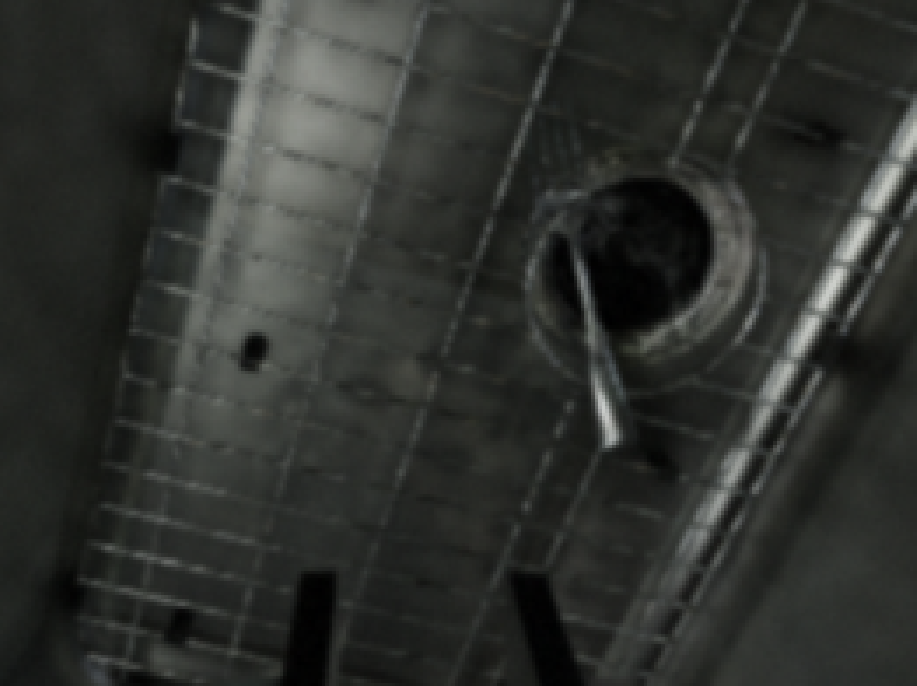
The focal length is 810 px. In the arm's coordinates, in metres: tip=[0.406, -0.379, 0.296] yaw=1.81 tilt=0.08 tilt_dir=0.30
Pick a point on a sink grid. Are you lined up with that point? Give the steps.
Sink grid: pixel (169, 148)
Spot straight below the gripper: (392, 234)
Gap right in the picture ≈ -0.104 m
Gap up in the picture ≈ 0.049 m
Picture right, in the arm's axes = (cos(yaw), sin(yaw)) = (cos(1.81), sin(1.81)) = (-0.237, 0.972)
Picture up, in the arm's axes = (-sin(yaw), cos(yaw)) = (-0.972, -0.237)
Move = gap right × picture right + gap up × picture up = -0.104 × (-0.237, 0.972) + 0.049 × (-0.972, -0.237) = (-0.023, -0.113) m
Goal = tip + move = (0.406, -0.379) + (-0.023, -0.113) = (0.383, -0.492) m
Length of the move = √((-0.023)² + (-0.113)²) = 0.115 m
Lined up (within 0.02 m)? 0.115 ≥ 0.02, so no
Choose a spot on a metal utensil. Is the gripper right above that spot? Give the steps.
Metal utensil: pixel (614, 435)
Spot straight below the gripper: (392, 234)
Gap right in the picture ≈ 0.115 m
Gap up in the picture ≈ -0.098 m
Picture right, in the arm's axes = (cos(yaw), sin(yaw)) = (cos(1.81), sin(1.81)) = (-0.237, 0.972)
Picture up, in the arm's axes = (-sin(yaw), cos(yaw)) = (-0.972, -0.237)
Move = gap right × picture right + gap up × picture up = 0.115 × (-0.237, 0.972) + (-0.098) × (-0.972, -0.237) = (0.068, 0.135) m
Goal = tip + move = (0.406, -0.379) + (0.068, 0.135) = (0.474, -0.244) m
Length of the move = √(0.068² + 0.135²) = 0.151 m
Lined up (within 0.02 m)? 0.151 ≥ 0.02, so no
